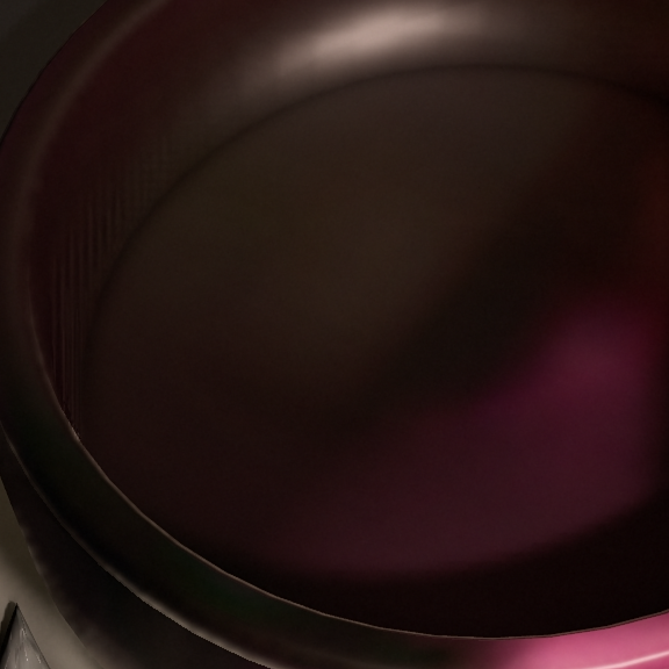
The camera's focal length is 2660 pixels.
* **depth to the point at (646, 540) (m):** 0.617
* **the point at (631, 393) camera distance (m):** 0.642
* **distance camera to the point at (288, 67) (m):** 0.688
